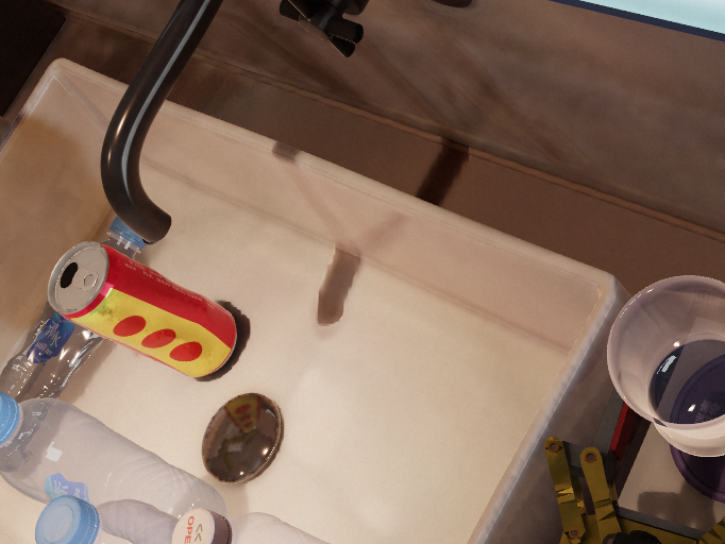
| the drink can @ (174, 336) distance from lens | 99.0 cm. |
| the clear cup @ (718, 355) / the dark drain plug @ (240, 434) distance | 40.9 cm. |
| the dark drain plug @ (240, 434) distance to camera | 98.9 cm. |
| closer to camera (the bottle cap @ (195, 532) vs point (64, 166)) | The bottle cap @ (195, 532). |
| distance from the drink can @ (174, 336) to the bottle cap @ (195, 532) | 26.4 cm. |
